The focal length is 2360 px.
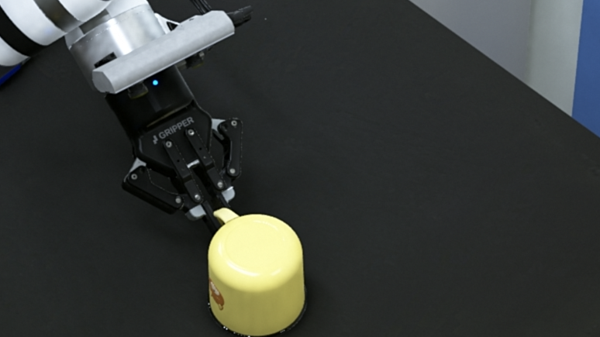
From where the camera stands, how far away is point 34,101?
95.83 inches

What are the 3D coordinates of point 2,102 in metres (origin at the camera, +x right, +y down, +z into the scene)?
(-0.306, -0.068, 2.434)

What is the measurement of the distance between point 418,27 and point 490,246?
0.308 m

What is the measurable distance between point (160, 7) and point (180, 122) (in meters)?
0.297

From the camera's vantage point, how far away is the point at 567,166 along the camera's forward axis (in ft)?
7.748

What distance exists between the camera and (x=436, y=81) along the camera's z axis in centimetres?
244.2

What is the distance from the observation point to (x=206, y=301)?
225.7cm

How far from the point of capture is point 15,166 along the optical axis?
2375 millimetres

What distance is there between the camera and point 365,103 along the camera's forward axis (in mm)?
2424

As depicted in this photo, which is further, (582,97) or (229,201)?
(582,97)

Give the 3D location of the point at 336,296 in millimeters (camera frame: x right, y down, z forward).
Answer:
(35, 123, 2258)

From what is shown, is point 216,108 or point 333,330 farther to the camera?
point 216,108

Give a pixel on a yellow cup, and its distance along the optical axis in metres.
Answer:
[256, 261], 2.176 metres

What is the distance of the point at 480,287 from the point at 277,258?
8.42 inches

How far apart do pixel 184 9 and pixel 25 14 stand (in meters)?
0.395

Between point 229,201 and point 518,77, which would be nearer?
point 229,201

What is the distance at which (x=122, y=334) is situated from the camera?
2233 mm

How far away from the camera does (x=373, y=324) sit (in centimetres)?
223.5
